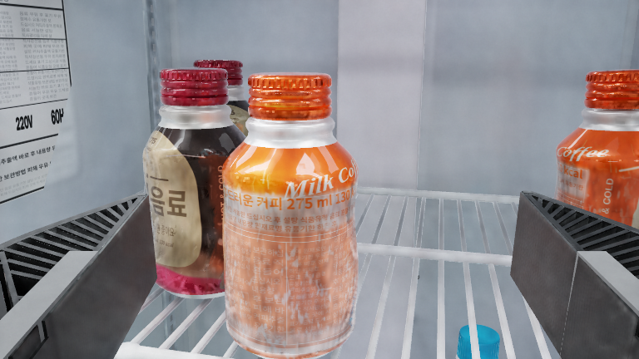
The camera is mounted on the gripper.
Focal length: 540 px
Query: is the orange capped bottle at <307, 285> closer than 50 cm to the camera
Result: yep
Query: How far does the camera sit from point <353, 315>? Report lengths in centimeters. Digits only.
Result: 26.3
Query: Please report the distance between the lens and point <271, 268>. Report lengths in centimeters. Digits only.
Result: 23.4
